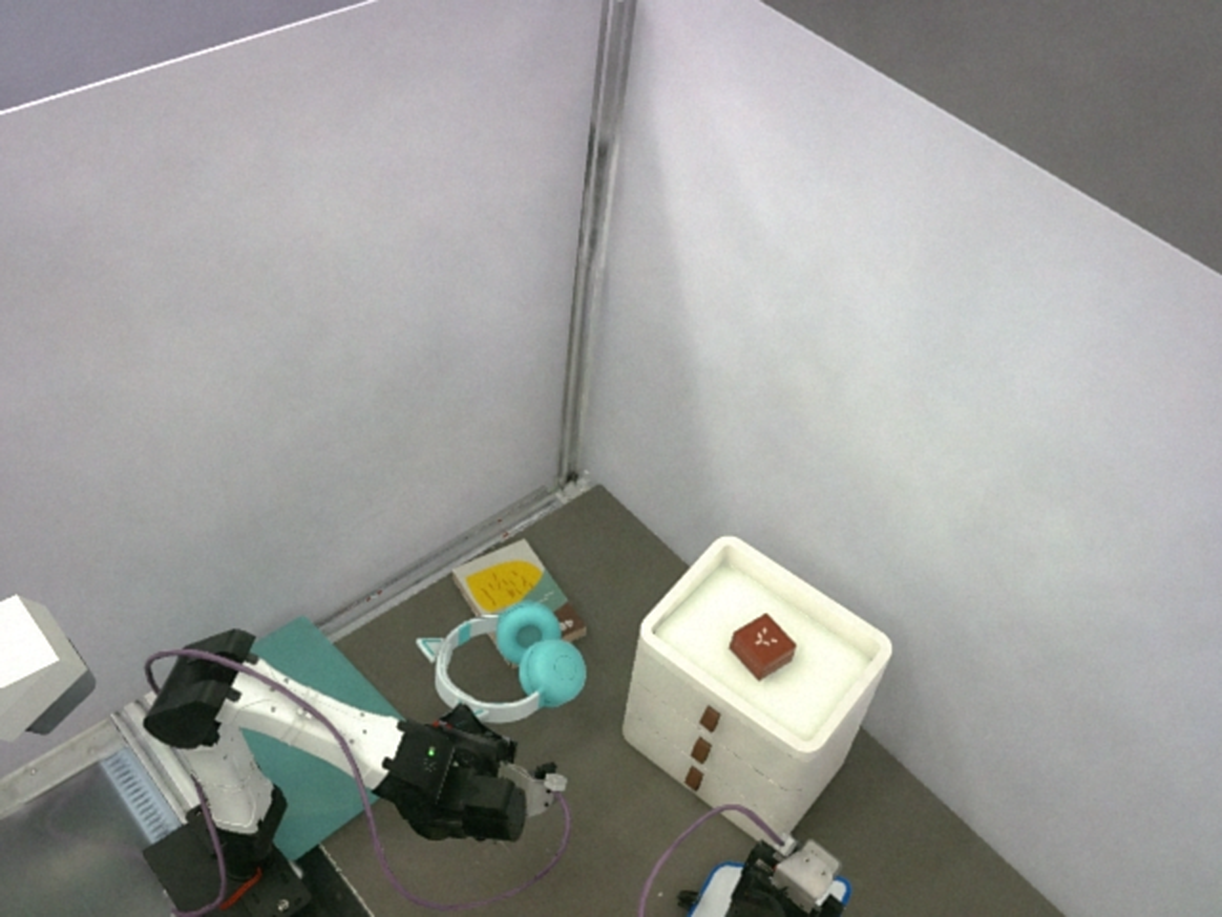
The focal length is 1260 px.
[request] Find the true width of the reddish-brown box at <772, 644>.
[reply] approximately 0.07 meters
